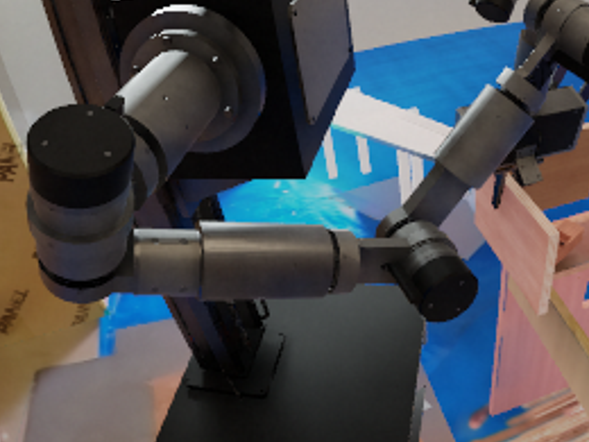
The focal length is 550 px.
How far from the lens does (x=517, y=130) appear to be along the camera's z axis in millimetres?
490

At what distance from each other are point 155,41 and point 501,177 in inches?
17.90

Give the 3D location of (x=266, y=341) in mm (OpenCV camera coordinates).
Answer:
(-65, 257, 1180)

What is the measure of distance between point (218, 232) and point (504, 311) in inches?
30.22

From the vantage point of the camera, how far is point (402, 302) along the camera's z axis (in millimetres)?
1204

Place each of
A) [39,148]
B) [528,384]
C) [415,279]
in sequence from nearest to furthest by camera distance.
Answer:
1. [39,148]
2. [415,279]
3. [528,384]

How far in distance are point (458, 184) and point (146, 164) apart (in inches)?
12.00

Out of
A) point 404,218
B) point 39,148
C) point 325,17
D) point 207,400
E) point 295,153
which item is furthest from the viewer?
point 207,400

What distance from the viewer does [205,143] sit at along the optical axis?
1.859ft

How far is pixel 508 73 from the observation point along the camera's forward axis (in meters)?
0.487

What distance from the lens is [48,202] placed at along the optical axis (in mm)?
338

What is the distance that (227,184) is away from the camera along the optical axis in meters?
0.756

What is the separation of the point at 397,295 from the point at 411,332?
0.364 feet

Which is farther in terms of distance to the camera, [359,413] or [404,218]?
[359,413]

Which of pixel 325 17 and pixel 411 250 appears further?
pixel 325 17

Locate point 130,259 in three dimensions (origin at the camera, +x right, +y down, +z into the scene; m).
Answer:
(-0.132, 0.030, 0.432)

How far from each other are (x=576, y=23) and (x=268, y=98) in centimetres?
31.1

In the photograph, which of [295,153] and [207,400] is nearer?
[295,153]

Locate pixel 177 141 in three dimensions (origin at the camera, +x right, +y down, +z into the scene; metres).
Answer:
(-0.096, -0.063, 0.443)

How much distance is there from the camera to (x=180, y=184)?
781 mm

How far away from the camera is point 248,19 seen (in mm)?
505

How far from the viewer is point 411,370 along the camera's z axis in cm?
106.0

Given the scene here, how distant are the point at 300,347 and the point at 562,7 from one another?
891mm
